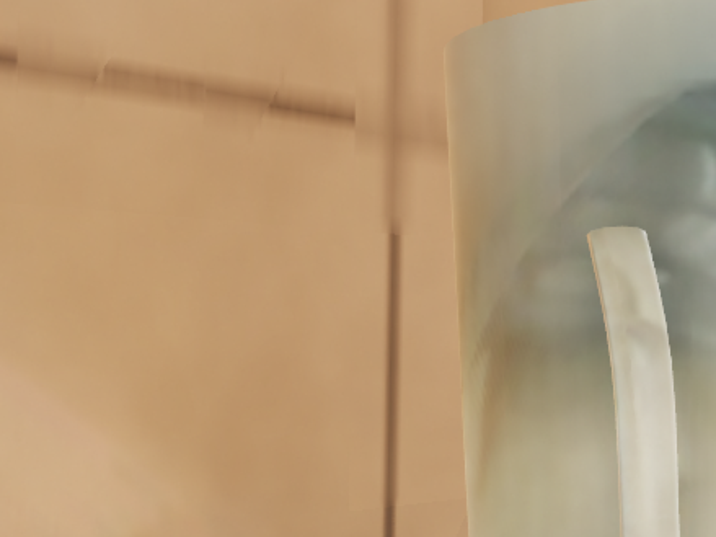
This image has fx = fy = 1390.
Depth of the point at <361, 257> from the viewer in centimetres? 48.3 cm.
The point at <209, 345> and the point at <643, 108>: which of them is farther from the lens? The point at <209, 345>.
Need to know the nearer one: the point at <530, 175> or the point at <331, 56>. The point at <530, 175>.
